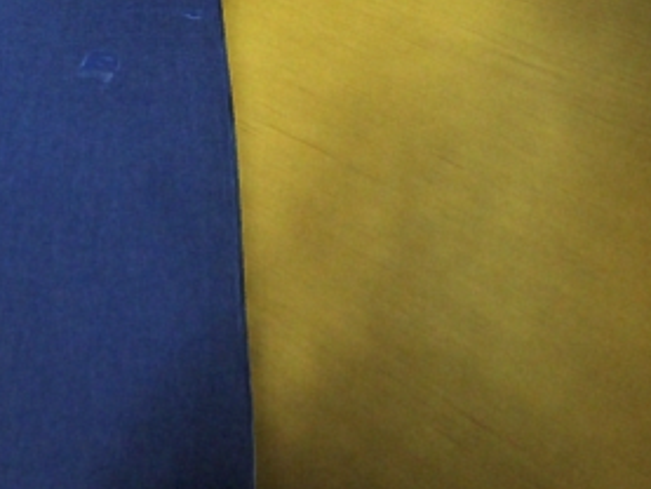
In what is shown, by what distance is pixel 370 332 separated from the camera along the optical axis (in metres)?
0.167

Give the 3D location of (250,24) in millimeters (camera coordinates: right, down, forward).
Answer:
(-30, -83, 220)

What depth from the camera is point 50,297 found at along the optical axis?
0.148m

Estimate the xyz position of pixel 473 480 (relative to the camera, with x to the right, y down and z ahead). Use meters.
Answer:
(0.033, 0.056, 0.153)

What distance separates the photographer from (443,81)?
219 millimetres

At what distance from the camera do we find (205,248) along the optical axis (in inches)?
6.48

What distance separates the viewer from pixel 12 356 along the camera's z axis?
139 mm

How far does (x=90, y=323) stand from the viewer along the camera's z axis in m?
0.147

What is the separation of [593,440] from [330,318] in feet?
0.229

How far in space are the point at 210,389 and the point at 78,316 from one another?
0.040 metres

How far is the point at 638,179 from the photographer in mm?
209

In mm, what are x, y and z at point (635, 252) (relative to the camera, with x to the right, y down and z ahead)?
(87, 2, 195)

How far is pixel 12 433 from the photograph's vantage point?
130 mm

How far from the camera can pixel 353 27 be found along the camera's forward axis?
8.94 inches

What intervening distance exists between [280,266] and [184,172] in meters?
0.041

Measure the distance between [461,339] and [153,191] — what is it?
96 millimetres
